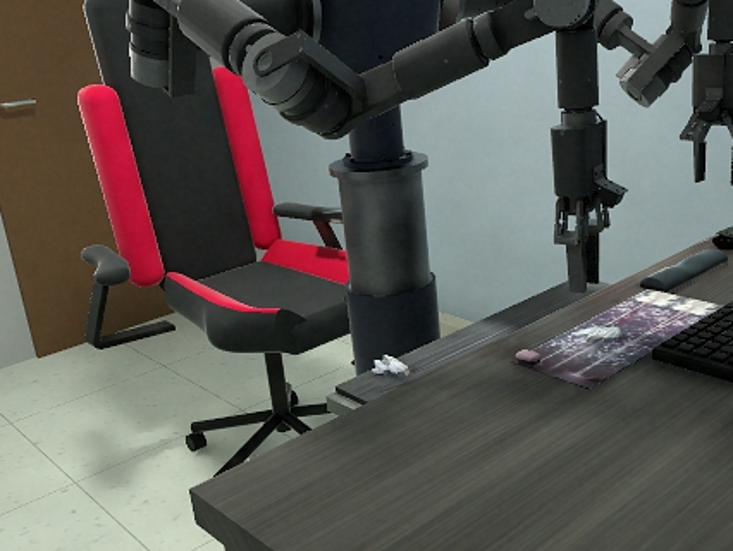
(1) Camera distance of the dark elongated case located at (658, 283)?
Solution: 1.21 m
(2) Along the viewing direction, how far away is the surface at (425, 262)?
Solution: 1.65 m
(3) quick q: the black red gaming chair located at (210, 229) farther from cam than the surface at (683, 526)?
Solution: Yes
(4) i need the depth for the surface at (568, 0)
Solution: 0.90 m
